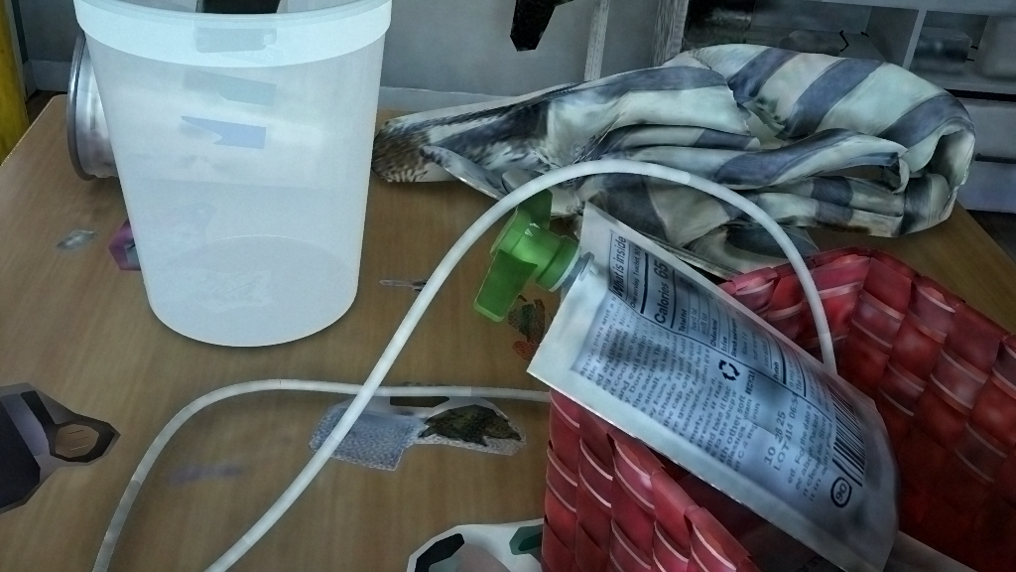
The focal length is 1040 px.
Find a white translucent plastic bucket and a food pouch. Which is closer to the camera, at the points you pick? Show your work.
White translucent plastic bucket: pixel (256, 239), depth ≈ 37.6 cm
Food pouch: pixel (623, 358), depth ≈ 25.4 cm
Depths: 25.4 < 37.6
Closer to the camera: food pouch
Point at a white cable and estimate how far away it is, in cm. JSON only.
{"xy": [254, 536], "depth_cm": 27.6}
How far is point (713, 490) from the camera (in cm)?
31.9
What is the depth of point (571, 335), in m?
0.25
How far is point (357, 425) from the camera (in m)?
0.37
